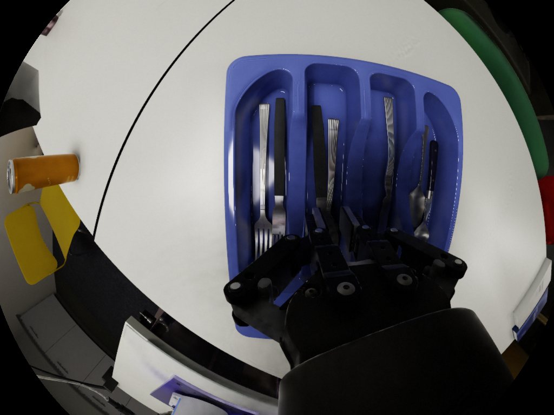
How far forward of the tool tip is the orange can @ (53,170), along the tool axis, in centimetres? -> 2.6
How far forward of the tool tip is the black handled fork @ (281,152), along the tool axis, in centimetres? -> 7.2
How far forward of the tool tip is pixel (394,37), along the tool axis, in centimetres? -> 11.4
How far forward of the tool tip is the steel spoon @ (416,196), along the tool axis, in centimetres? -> 6.7
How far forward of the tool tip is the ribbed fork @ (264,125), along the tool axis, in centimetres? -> 8.3
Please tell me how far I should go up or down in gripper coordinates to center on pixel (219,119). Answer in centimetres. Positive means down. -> -8.5
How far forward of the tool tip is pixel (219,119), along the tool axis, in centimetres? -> 9.3
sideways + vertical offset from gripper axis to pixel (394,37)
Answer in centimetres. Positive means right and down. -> [11.6, -22.7]
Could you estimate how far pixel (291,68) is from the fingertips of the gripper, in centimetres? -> 14.8
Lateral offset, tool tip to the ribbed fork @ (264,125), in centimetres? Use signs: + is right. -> -6.4
